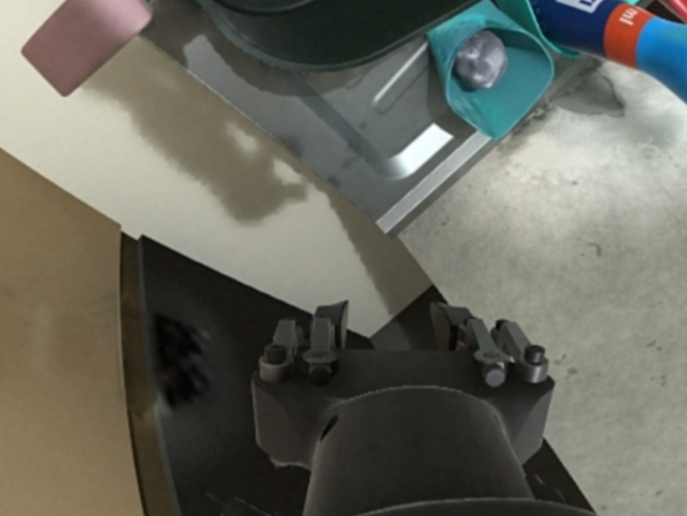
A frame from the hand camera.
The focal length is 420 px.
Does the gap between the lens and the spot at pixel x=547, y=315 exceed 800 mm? no
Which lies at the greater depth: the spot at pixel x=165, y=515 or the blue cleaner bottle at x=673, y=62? Farther: the spot at pixel x=165, y=515
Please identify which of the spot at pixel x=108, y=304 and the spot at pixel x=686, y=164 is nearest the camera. The nearer one is the spot at pixel x=686, y=164.
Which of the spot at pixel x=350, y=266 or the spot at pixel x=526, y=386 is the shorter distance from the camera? Going with the spot at pixel x=526, y=386.
